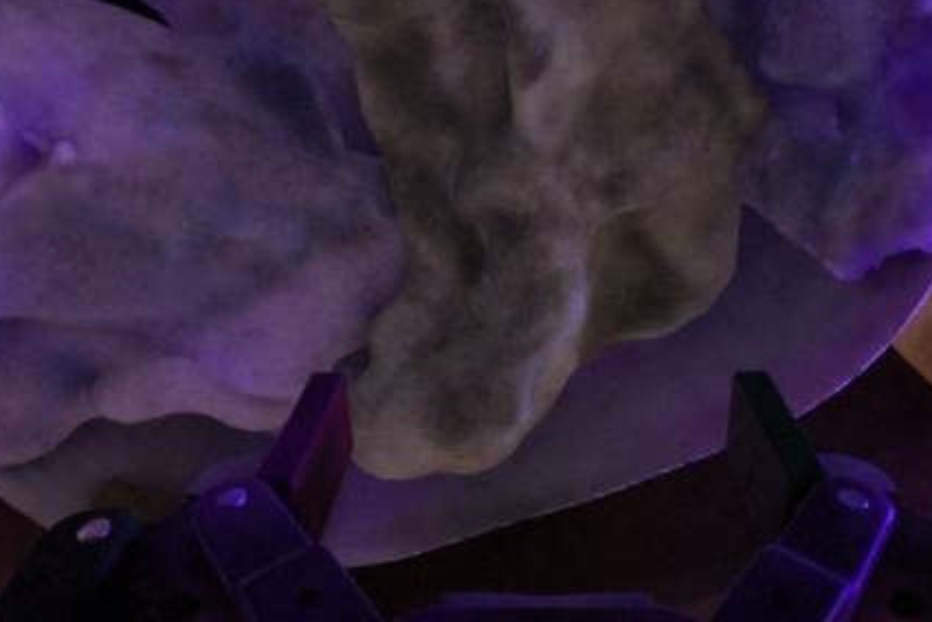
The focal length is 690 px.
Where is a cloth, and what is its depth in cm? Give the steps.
Pixel: (493, 38)
Edges: (371, 130), (753, 82)
Size in pixels = √((753 - 371)² + (130 - 82)²) = 385 px
True size ≈ 15.3 cm
Depth = focal length · true size / size in pixels = 690 · 15.3 / 385 = 27.4 cm
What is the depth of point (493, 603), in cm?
9.5
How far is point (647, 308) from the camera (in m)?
0.291
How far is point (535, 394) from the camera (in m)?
0.270
